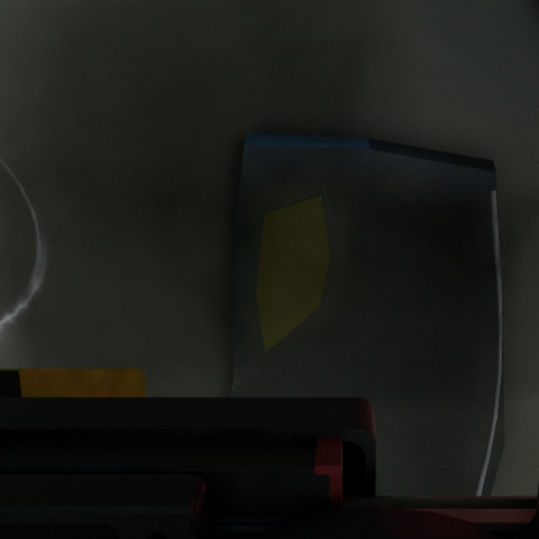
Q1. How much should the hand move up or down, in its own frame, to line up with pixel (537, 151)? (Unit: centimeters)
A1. Up 5.0 centimeters.

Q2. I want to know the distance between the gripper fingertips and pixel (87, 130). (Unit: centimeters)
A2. Roughly 9.1 centimeters.

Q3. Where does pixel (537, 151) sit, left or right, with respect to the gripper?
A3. Right.

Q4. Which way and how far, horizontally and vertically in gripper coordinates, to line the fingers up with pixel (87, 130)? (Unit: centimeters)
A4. Left 6.5 centimeters / up 5.5 centimeters.

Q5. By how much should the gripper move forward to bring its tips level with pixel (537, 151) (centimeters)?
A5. Roughly 3.3 centimeters.

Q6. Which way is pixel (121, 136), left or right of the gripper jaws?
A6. Left.

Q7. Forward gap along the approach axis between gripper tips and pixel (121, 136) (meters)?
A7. Roughly 0.032 meters.

